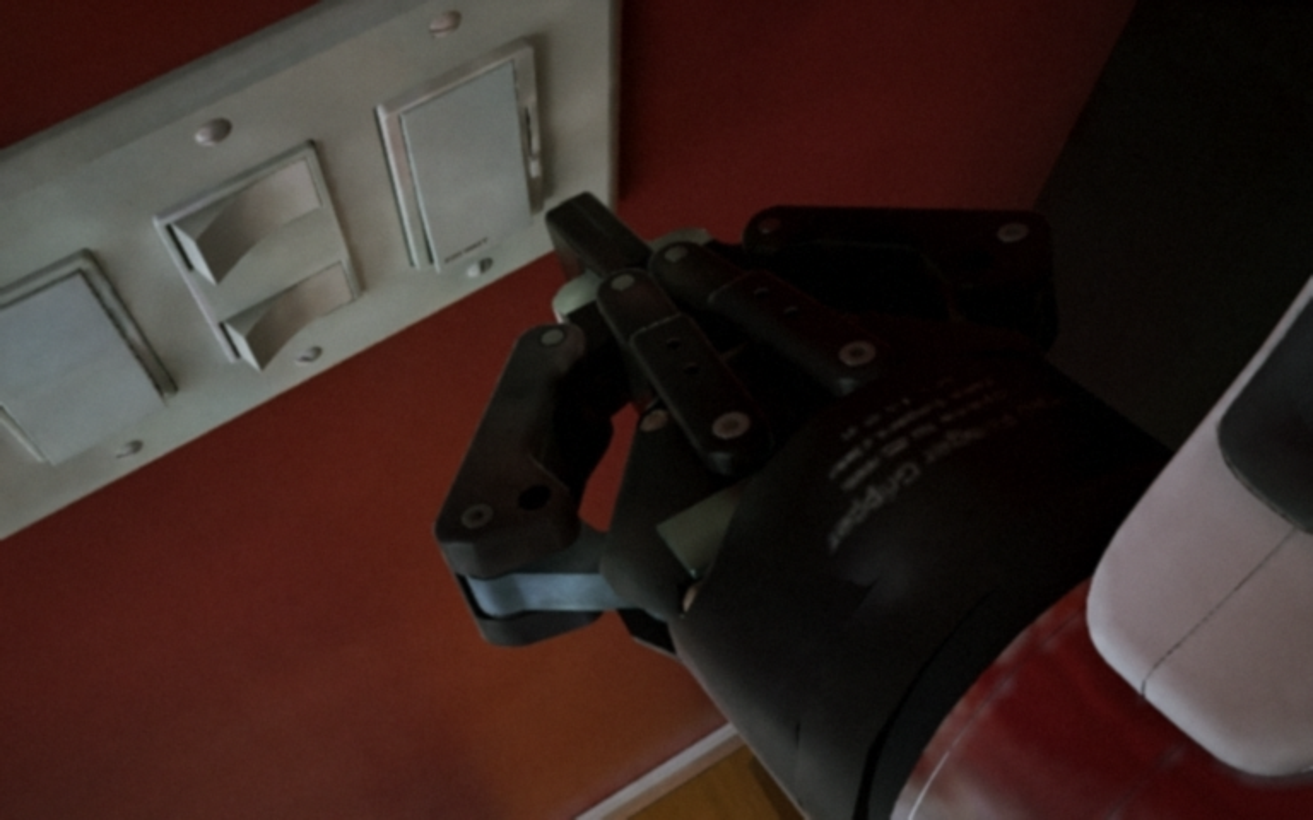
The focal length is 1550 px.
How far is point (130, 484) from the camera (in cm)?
37.7
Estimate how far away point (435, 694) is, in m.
0.72
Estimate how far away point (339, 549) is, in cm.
49.2
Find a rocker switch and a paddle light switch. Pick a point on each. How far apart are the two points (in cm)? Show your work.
Rocker switch: at (236, 231), depth ≈ 29.5 cm
Paddle light switch: at (86, 393), depth ≈ 31.5 cm
Gap across the image ≈ 4.7 cm
Depth gap = 31.5 − 29.5 = 2.0 cm
Straight-line distance = √(gap across the image² + depth gap²) = √(4.7² + 2.0²) = 5.1 cm
